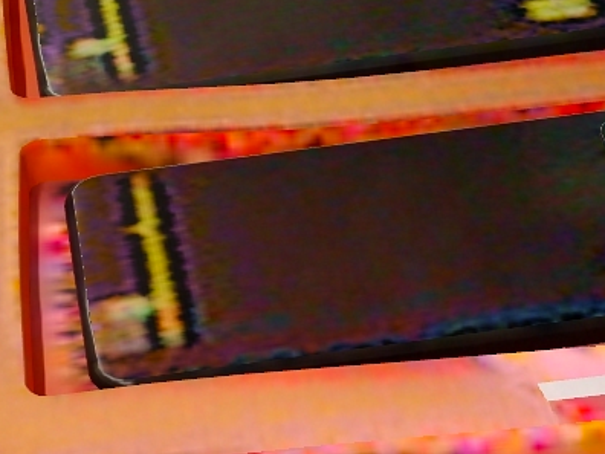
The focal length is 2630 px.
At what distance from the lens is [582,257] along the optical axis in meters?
0.54

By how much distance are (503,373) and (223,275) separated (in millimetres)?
69

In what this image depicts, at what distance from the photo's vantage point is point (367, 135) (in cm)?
58.3

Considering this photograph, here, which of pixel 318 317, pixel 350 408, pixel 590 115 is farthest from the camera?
pixel 590 115

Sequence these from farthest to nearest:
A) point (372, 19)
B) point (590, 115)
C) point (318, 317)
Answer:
point (372, 19)
point (590, 115)
point (318, 317)

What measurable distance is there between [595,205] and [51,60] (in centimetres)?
13.7

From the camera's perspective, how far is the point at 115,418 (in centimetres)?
49.1

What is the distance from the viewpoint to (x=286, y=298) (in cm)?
53.1

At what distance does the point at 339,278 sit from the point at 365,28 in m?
0.10

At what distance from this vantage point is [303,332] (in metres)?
0.52

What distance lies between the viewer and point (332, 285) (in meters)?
0.53

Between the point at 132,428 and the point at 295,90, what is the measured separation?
0.422 ft

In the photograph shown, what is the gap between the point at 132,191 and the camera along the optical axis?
564 mm

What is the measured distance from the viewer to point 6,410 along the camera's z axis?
19.44 inches

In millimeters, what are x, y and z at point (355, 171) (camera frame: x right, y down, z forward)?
(11, -12, 566)

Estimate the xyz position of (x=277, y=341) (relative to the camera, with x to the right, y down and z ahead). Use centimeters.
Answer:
(-0.5, 2.3, 52.0)

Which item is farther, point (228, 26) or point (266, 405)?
point (228, 26)

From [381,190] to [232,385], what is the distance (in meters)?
0.08

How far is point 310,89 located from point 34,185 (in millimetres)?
67

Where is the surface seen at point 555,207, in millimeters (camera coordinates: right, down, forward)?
(53, -4, 552)

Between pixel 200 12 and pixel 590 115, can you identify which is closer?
pixel 590 115

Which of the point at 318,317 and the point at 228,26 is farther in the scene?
the point at 228,26

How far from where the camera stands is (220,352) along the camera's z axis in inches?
20.38
